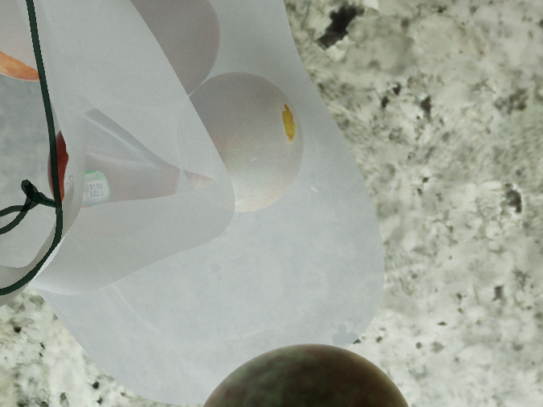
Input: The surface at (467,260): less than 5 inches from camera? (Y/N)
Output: N
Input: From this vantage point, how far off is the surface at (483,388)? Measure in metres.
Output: 0.313 metres
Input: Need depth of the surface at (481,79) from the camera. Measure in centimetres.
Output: 28.3 centimetres
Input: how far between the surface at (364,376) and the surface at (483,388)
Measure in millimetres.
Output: 211 millimetres
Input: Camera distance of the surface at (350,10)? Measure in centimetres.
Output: 28.2 centimetres
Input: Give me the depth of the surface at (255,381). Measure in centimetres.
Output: 14.5 centimetres
